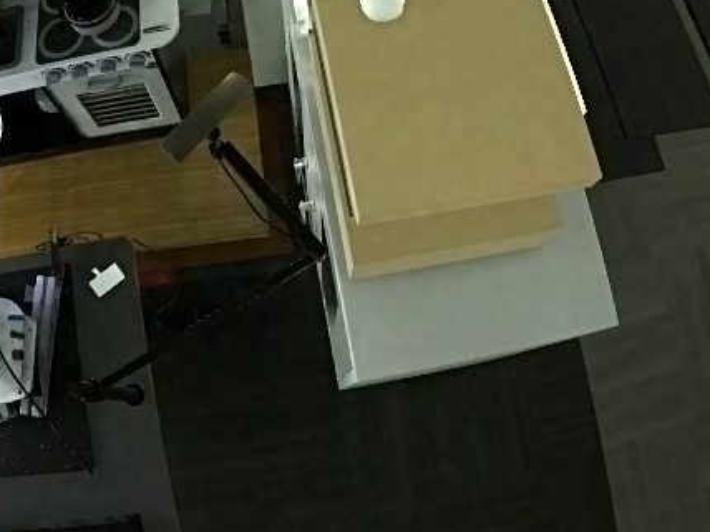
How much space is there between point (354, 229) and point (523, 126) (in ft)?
0.934

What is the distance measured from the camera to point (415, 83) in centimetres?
81.9

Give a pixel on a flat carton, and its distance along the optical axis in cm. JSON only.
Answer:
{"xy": [473, 88], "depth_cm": 82.2}

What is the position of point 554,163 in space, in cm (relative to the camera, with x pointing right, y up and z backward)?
(26.1, 13.1, -80.6)

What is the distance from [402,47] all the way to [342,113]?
0.130 meters

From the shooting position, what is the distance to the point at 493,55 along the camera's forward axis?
0.834m

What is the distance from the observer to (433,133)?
805 millimetres

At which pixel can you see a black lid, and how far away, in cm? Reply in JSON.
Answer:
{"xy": [80, 7], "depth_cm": 125.9}

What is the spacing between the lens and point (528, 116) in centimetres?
81.8

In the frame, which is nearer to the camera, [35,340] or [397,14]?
[397,14]

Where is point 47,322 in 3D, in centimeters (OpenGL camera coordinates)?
(-64.5, -12.7, -125.3)

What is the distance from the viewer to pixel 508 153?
0.805m

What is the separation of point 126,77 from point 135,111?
0.665 ft

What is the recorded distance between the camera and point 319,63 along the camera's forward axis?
99.0 centimetres

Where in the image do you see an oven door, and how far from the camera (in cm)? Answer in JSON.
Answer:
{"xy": [85, 96], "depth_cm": 152.0}

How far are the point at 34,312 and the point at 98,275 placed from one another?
0.166 meters

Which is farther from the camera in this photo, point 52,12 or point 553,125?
point 52,12

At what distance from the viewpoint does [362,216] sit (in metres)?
0.778

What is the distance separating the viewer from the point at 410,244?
93.6cm

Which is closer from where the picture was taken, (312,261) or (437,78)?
(437,78)
